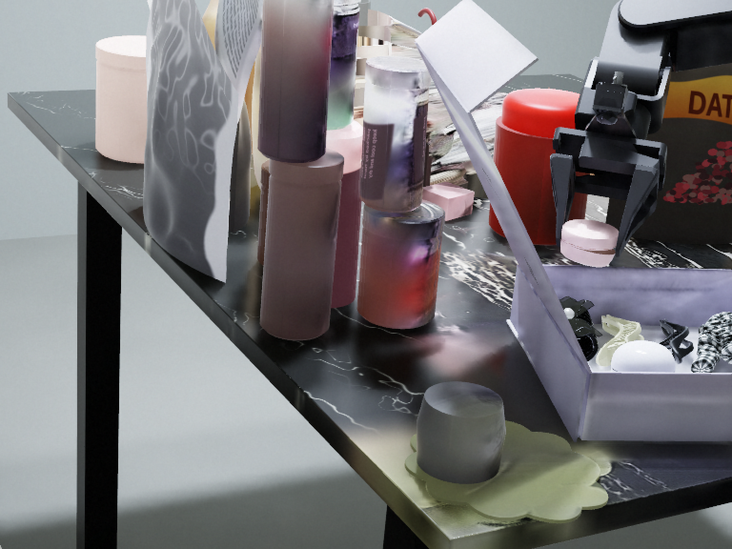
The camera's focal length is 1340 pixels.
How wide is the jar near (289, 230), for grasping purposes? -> 61 millimeters
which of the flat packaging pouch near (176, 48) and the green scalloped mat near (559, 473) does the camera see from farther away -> the flat packaging pouch
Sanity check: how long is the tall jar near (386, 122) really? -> 108 millimeters
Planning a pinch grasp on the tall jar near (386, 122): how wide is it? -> 55 millimeters
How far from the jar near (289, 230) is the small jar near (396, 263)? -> 109 millimeters
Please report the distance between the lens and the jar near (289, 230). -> 1122 millimeters
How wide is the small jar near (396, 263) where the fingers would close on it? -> 70 millimeters
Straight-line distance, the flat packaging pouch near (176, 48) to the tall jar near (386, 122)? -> 269 millimeters
